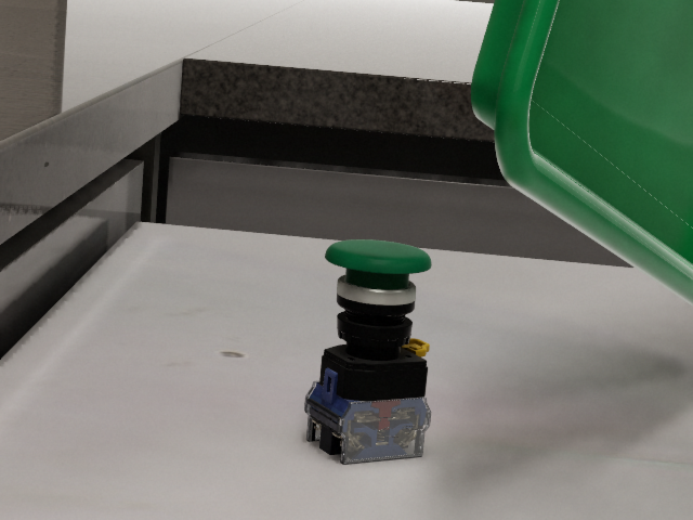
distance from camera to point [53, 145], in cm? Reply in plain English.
That's 67.5 cm.
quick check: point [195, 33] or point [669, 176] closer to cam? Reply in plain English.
It's point [669, 176].
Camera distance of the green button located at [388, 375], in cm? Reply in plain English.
Somewhere near 56.5 cm.
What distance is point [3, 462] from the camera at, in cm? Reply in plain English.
Estimated at 53.7 cm.
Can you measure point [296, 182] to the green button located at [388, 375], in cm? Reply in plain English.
Straight line: 50.7 cm.
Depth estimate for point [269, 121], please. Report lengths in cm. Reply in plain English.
103.3 cm.
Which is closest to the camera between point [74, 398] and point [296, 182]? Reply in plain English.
Point [74, 398] is closer.
